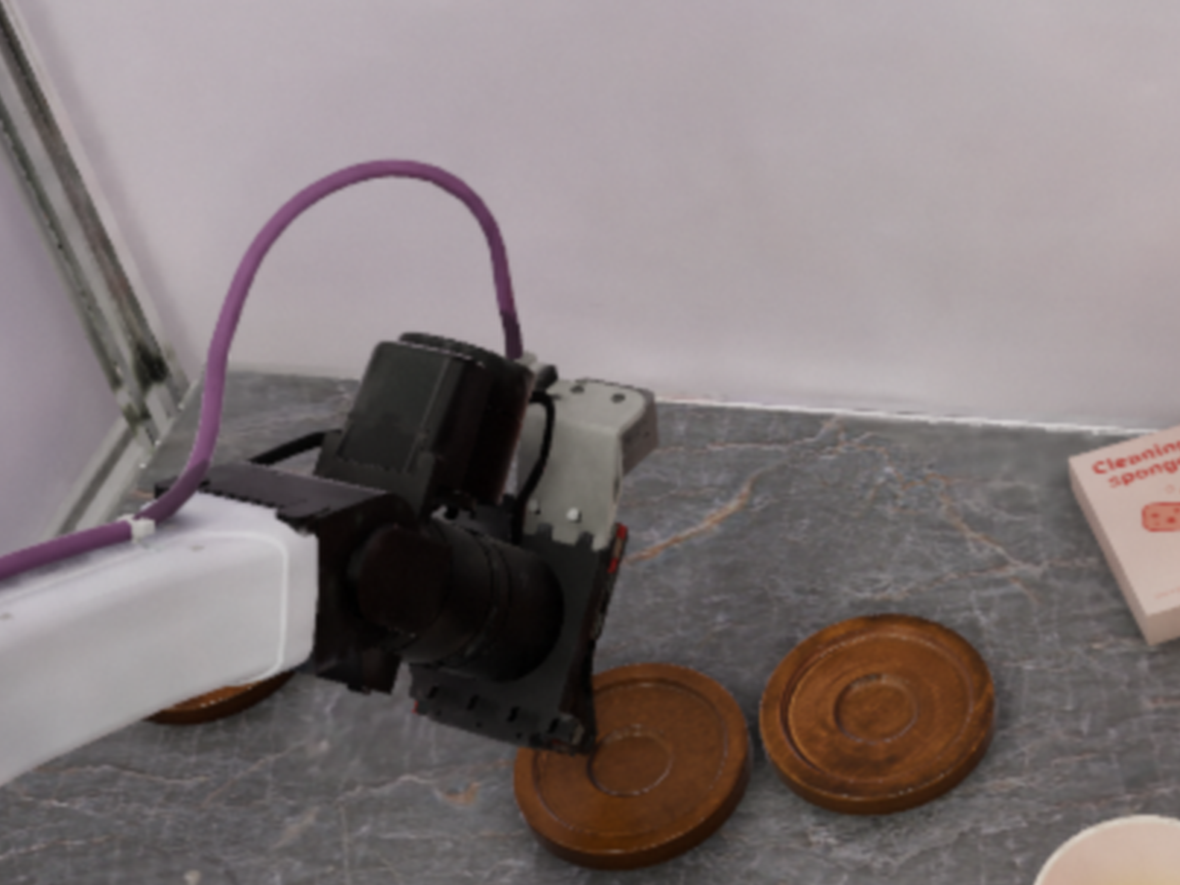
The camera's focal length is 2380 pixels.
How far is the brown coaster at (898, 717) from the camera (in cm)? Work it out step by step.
Real size ~ 11.1 cm
Edges: (759, 714), (995, 714)
Size in pixels = 995 - 759 = 236 px
Depth = focal length * real size / size in pixels = 2380 * 11.1 / 236 = 111.9 cm
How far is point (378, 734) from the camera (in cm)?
114.6
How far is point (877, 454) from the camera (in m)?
1.249
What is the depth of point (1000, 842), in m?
1.053
